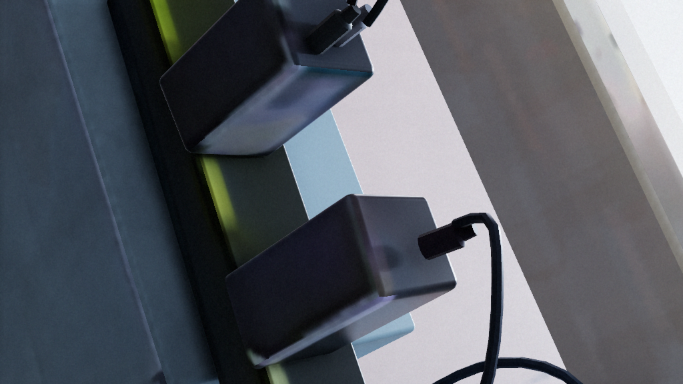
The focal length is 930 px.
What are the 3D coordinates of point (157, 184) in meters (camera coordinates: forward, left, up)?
(0.358, 0.071, 0.003)

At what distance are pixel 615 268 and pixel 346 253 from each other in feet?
5.146

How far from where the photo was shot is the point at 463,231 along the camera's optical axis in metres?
0.283

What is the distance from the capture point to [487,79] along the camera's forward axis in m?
1.949

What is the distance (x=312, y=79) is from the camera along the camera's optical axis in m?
0.312

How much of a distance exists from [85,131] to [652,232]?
4.992ft

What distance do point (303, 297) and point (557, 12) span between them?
1652mm

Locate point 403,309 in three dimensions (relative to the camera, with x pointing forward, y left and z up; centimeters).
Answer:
(30.4, -2.0, -3.8)

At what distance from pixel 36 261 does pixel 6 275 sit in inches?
0.96

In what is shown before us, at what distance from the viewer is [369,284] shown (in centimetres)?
27.7

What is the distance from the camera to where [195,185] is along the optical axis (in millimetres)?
342

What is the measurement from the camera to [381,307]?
0.285m

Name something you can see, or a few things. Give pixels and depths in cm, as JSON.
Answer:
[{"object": "black cable", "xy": [444, 236], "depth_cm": 28.4}]

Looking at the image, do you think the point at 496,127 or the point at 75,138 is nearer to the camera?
the point at 75,138

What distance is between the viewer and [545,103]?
1858mm

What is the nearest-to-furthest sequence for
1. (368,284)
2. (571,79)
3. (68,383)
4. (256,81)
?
(368,284)
(256,81)
(68,383)
(571,79)

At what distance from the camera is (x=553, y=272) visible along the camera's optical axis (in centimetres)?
184.7

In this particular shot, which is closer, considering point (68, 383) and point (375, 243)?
point (375, 243)
